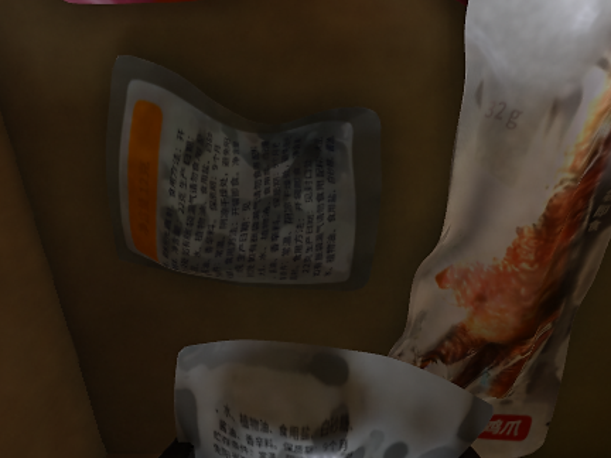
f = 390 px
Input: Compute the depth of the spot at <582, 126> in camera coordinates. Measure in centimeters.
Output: 9.3 centimeters, roughly.
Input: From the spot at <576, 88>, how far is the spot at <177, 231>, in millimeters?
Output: The distance is about 109 millimeters.
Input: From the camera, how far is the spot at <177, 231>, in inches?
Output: The depth is 4.6 inches.
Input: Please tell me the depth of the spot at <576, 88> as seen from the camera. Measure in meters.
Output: 0.093 meters.
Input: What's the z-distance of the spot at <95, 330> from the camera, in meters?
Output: It's roughly 0.144 meters from the lens.
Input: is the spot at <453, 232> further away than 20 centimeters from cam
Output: No
